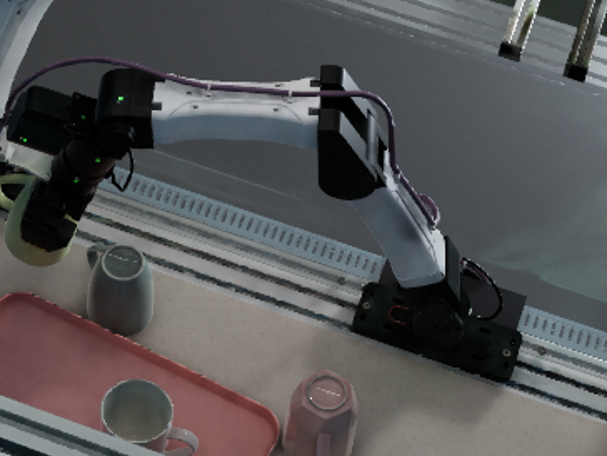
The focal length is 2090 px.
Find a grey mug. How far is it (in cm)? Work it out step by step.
Location: (129, 274)
Opposite edges: (120, 243), (120, 335)
Apparent size = 335 - 243 = 92 px
True size ≈ 11.6 cm
Distance from the camera = focal length × true size / apparent size = 2090 × 11.6 / 92 = 263.5 cm
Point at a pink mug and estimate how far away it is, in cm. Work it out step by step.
Location: (327, 425)
Opposite edges: (285, 421), (354, 435)
Apparent size = √((354 - 285)² + (435 - 421)²) = 70 px
True size ≈ 8.0 cm
Distance from the camera = focal length × true size / apparent size = 2090 × 8.0 / 70 = 238.9 cm
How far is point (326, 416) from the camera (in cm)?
233.3
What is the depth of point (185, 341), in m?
2.514
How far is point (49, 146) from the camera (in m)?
2.282
